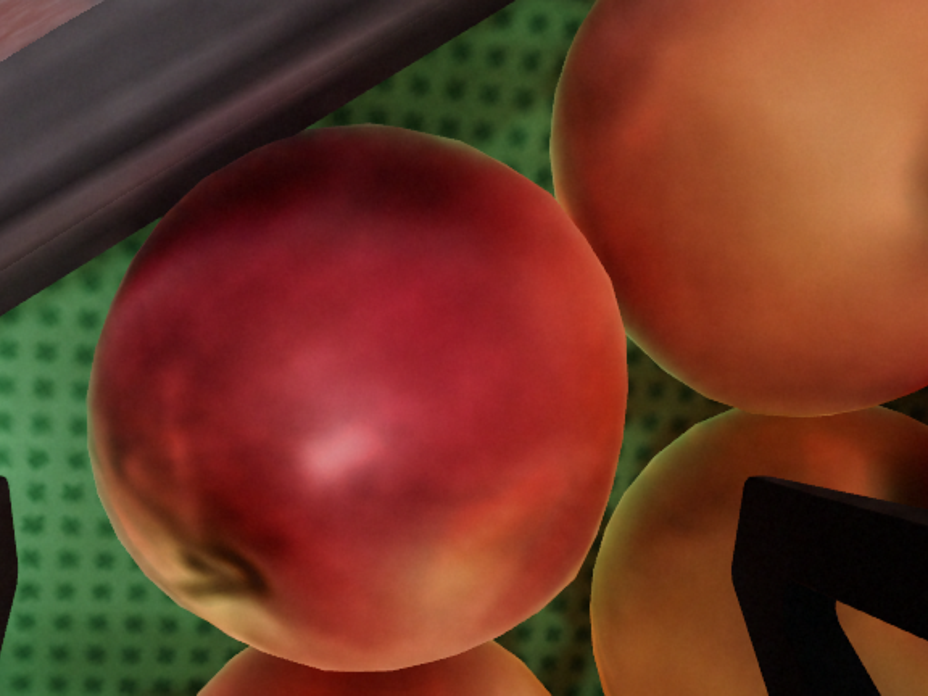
Prompt: Approach-axis distance from fingertips to the surface at (862, 348), please. Measure in centimeters. Tell me briefly.
Response: Something like 1.9 centimetres.

Prompt: Looking at the gripper, is the surface at (862, 348) off to its left or its right? Tell me briefly.
Response: That's right.

Prompt: Give the distance from the end effector fingertips to the surface at (659, 493). Measure in centimeters. Tell me briefly.
Response: roughly 6.3 centimetres

